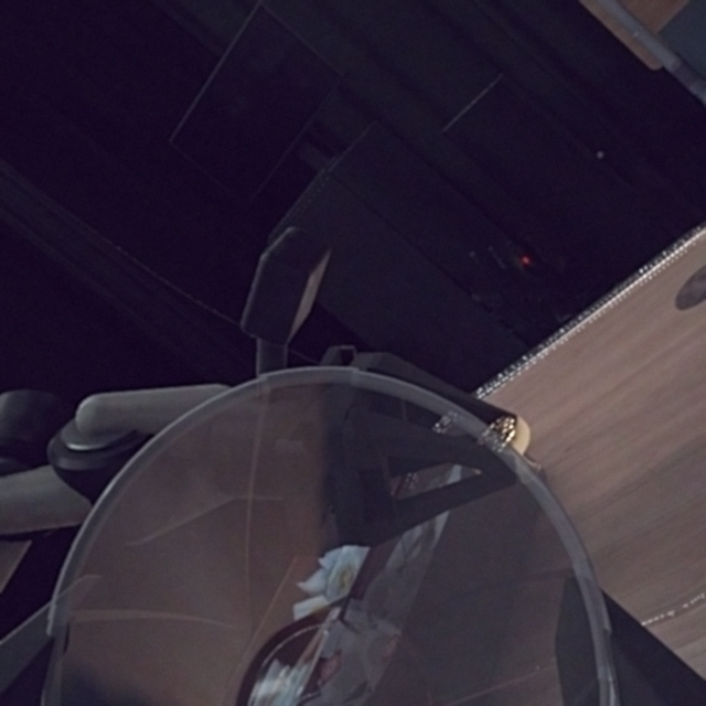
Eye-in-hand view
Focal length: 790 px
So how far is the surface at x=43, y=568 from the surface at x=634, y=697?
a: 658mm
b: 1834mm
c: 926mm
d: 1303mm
b
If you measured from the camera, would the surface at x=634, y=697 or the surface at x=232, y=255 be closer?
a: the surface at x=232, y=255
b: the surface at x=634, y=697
b
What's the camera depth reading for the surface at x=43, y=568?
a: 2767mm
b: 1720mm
b
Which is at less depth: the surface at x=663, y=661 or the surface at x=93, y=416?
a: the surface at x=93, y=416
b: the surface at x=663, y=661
b
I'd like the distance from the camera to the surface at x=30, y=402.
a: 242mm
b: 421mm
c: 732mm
b
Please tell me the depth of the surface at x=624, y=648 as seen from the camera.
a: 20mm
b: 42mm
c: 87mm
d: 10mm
c
